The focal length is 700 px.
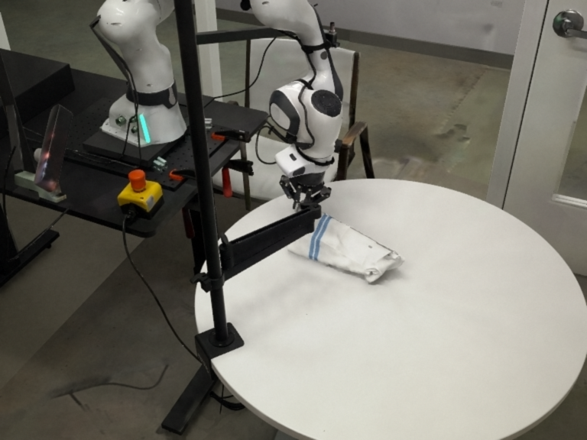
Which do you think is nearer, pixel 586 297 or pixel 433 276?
pixel 433 276

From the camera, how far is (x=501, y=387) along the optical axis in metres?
1.41

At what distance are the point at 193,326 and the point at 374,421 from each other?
1.27 metres

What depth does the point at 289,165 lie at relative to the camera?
5.075 ft

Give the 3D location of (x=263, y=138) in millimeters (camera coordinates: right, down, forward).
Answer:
(-118, -317, 2729)

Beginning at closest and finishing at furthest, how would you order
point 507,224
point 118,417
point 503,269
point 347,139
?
point 503,269 < point 507,224 < point 118,417 < point 347,139

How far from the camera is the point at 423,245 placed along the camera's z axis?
1.76 meters

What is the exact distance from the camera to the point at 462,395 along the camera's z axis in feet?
4.58

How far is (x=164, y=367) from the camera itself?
7.746 feet

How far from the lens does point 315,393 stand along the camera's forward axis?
4.605 feet

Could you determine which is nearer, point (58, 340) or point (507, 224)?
point (507, 224)

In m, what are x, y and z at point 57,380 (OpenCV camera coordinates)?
(-0.781, 0.533, 2.321)

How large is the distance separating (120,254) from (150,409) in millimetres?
796

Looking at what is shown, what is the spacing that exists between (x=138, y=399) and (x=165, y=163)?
901 mm

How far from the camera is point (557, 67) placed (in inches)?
90.20

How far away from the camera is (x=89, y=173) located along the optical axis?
1.78 metres

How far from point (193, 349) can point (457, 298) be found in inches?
44.07
